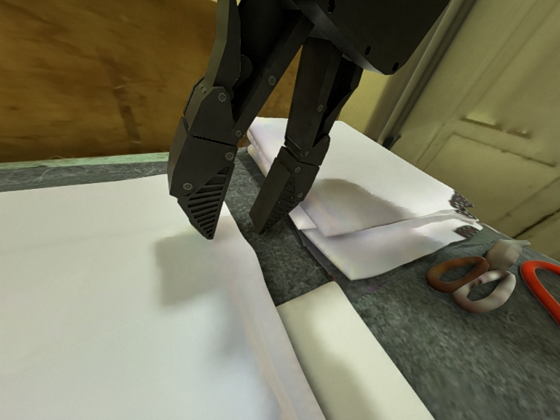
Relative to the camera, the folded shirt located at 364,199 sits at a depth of 19.1 centimeters.
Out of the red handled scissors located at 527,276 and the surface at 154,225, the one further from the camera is the red handled scissors located at 527,276.
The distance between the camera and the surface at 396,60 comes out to 7.8 centimeters.
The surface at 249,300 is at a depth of 9.8 centimeters.
